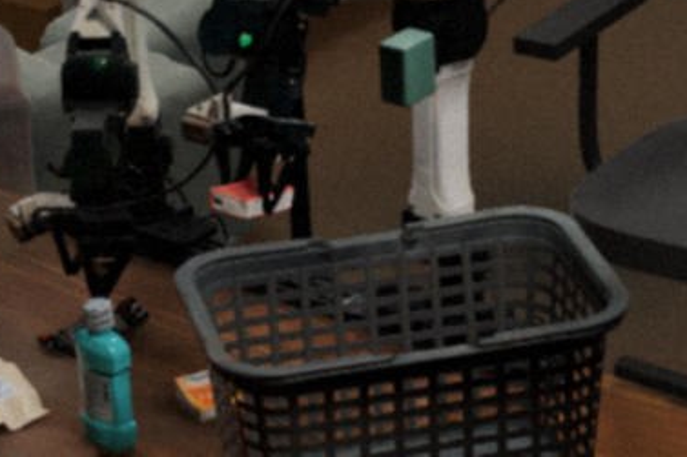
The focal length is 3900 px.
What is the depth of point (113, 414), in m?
4.29
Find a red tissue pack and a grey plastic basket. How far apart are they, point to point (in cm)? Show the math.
Red tissue pack: at (228, 199), depth ≈ 415.7 cm
Grey plastic basket: at (582, 332), depth ≈ 392.8 cm
Difference across the image ≈ 38.1 cm
Depth difference = 415.7 − 392.8 = 22.9 cm
Total distance = √(difference across the image² + depth difference²) = √(38.1² + 22.9²) = 44.5 cm
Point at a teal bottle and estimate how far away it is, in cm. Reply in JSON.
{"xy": [106, 399], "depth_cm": 428.9}
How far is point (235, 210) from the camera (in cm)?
415.2
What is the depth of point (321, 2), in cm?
414.7
